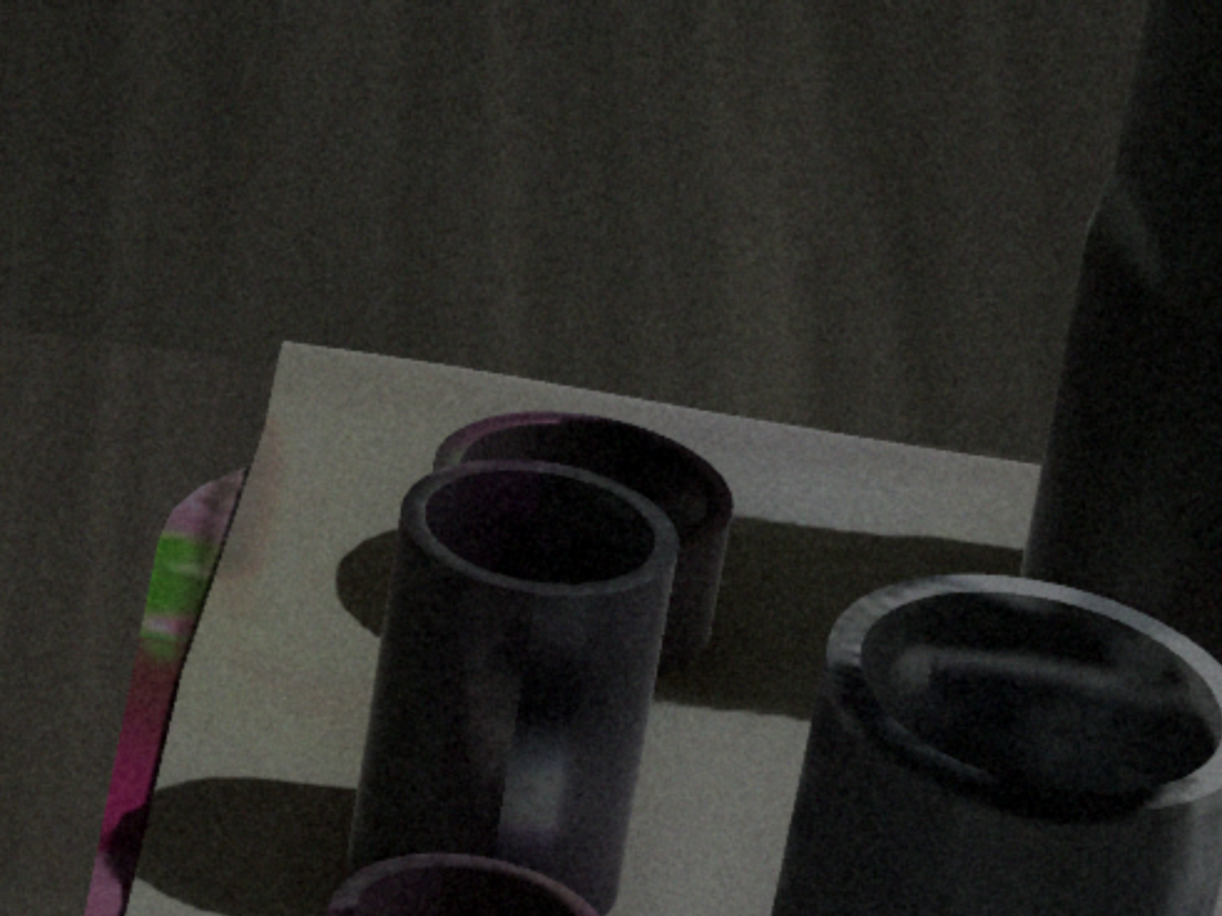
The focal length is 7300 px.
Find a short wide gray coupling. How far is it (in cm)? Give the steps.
Location: (1073, 775)
Edges: (794, 807), (1219, 895)
Size in the image = √((1219 − 794)² + (895 − 807)²) = 434 px
True size ≈ 3.4 cm
Depth = focal length × true size ÷ size in the image = 7300 × 3.4 ÷ 434 = 57.2 cm
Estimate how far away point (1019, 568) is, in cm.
68.3
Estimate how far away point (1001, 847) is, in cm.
56.0
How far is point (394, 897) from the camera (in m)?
0.57
